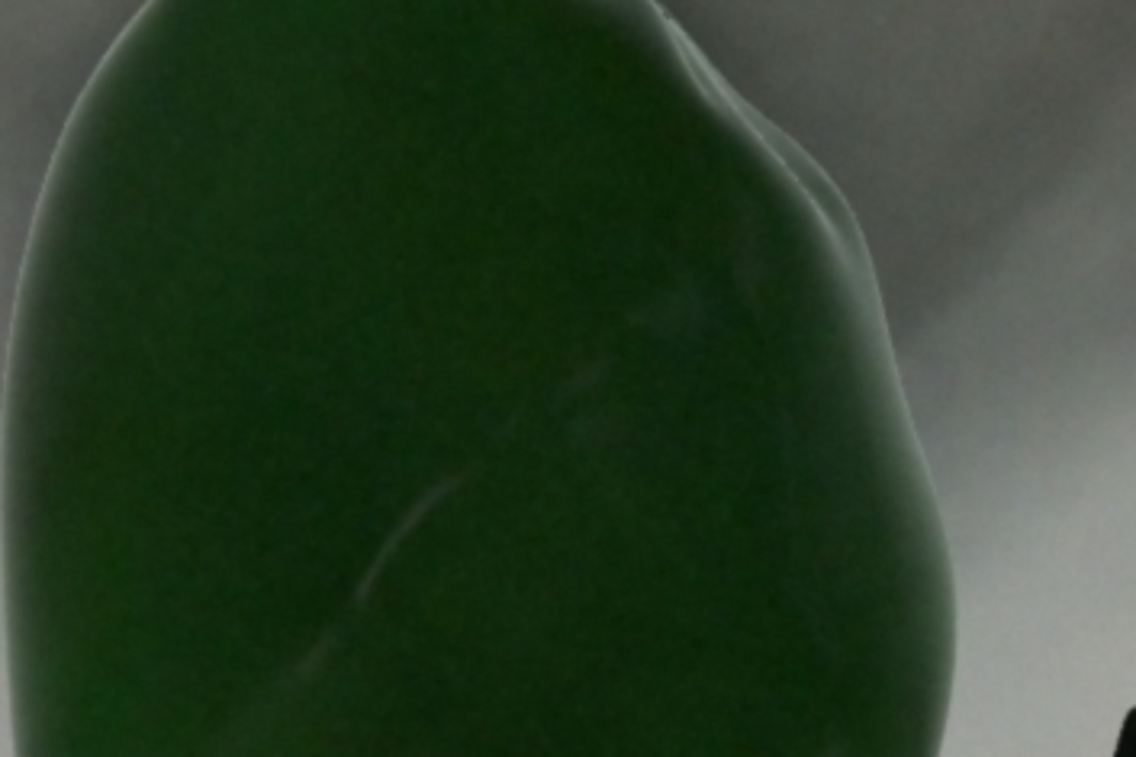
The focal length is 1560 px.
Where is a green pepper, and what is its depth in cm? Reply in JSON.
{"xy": [378, 726], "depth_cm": 9.9}
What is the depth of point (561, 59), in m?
0.10
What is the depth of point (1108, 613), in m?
0.21
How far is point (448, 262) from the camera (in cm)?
9.5
